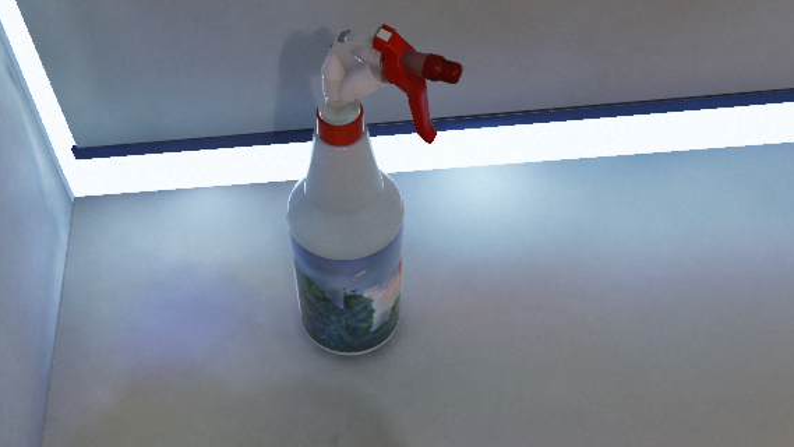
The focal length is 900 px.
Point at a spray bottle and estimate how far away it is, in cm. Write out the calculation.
Pixel: (346, 278)
Opposite edges: (290, 242), (403, 235)
Apparent size = sqrt((403 - 290)^2 + (242 - 235)^2) = 113 px
True size ≈ 8.3 cm
Depth = focal length * true size / apparent size = 900 * 8.3 / 113 = 66.1 cm
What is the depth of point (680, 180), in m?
0.826
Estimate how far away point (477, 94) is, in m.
0.810
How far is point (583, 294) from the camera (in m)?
0.775
